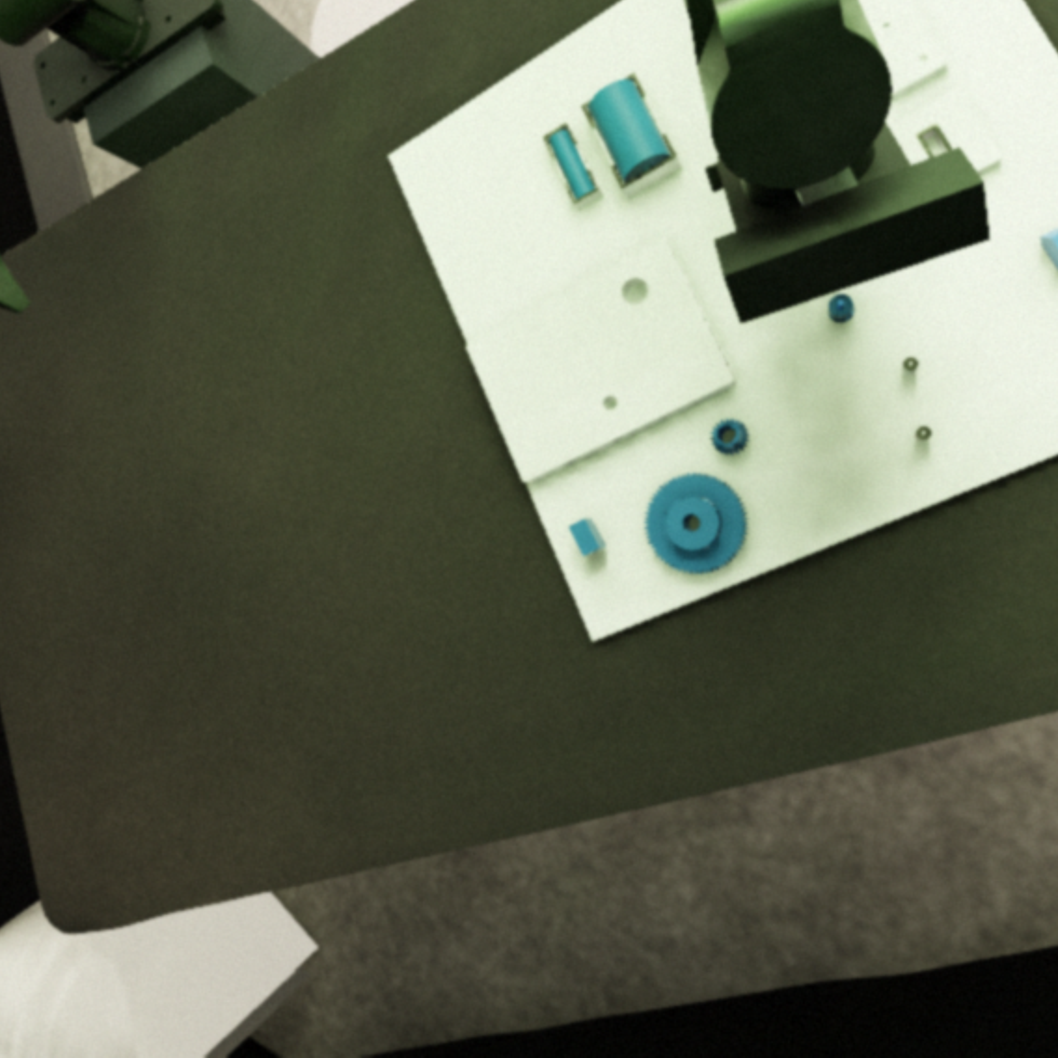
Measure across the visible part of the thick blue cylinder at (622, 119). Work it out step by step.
True span ≈ 6.0 cm
Edge pixels: (605, 85), (647, 169)
Apparent span = √((647 - 605)² + (169 - 85)²) = 94 px
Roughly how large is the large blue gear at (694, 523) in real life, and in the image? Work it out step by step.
True span ≈ 6.1 cm
Edge pixels: (644, 523), (746, 523)
Apparent span = 746 - 644 = 102 px
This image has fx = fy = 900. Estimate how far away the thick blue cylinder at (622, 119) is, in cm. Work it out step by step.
Distance from the camera = focal length × true span / apparent span = 900 × 6.0 / 94 = 57.4 cm
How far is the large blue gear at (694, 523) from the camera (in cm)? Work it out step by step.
Distance from the camera = focal length × true span / apparent span = 900 × 6.1 / 102 = 53.8 cm
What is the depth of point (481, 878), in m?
1.509
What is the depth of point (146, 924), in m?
1.491
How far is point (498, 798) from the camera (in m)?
0.612
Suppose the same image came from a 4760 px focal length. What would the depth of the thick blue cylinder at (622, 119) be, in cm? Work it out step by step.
Distance from the camera = focal length × true span / apparent span = 4760 × 6.0 / 94 = 303.8 cm
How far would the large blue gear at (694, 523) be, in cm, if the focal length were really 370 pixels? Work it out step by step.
Distance from the camera = focal length × true span / apparent span = 370 × 6.1 / 102 = 22.1 cm
